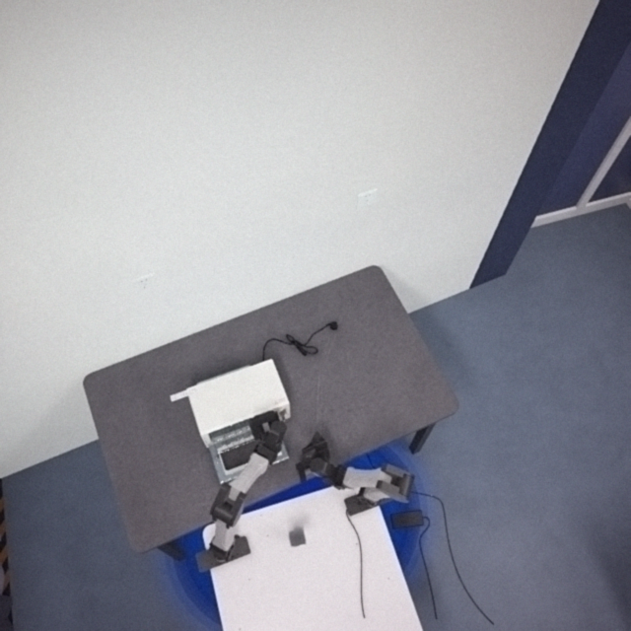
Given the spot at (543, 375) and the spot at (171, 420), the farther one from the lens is the spot at (543, 375).
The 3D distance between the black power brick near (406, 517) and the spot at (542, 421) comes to 3.1 ft.
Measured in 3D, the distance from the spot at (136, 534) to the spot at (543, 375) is 7.7 ft.
